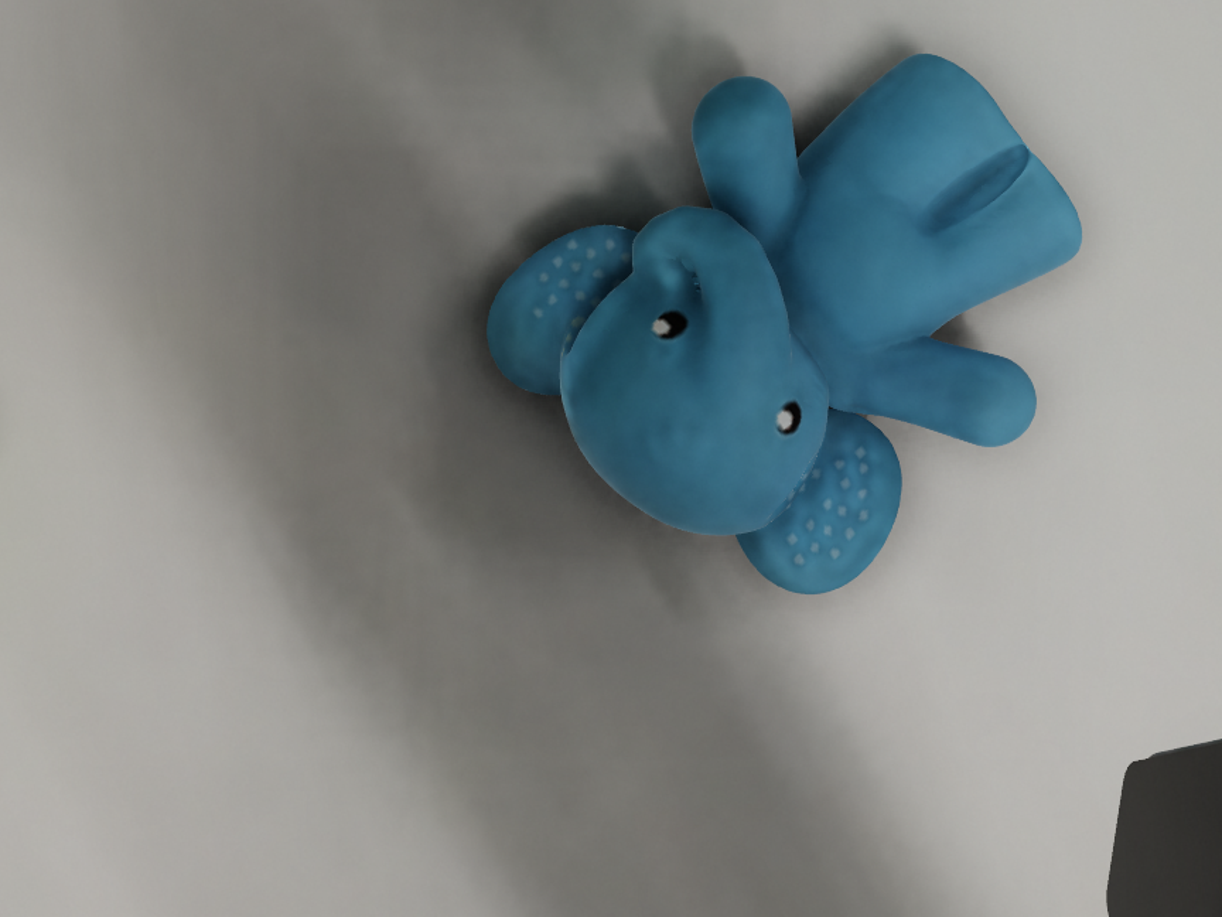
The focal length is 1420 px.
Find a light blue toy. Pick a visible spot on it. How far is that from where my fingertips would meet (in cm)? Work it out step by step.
Where the fingertips would meet: at (528, 828), depth ≈ 9.0 cm
Light blue toy: at (669, 344), depth ≈ 22.1 cm
Forward = object depth − fingertip depth = 22.1 − 9.0 = 13.1 cm
Right of the fingertips ≈ 1.5 cm
Down from the fingertips ≈ -2.5 cm
Straight-line distance = √(forward² + right² + down²) = √(13.1² + 1.5² + (-2.5)²) = 13.4 cm
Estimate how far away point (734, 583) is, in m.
0.255
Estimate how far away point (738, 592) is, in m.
0.255
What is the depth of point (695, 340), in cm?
22.1
